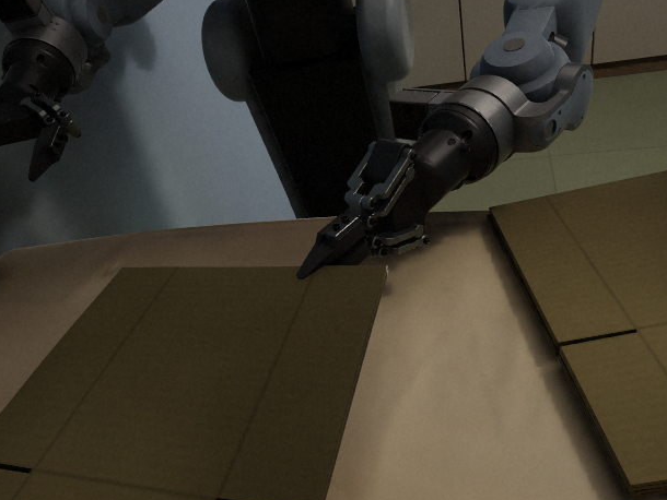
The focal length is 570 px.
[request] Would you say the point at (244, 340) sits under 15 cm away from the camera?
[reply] no
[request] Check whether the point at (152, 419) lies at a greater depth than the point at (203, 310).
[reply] no
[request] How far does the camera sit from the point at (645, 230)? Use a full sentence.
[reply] The estimated depth of the point at (645, 230) from the camera is 44.4 cm.
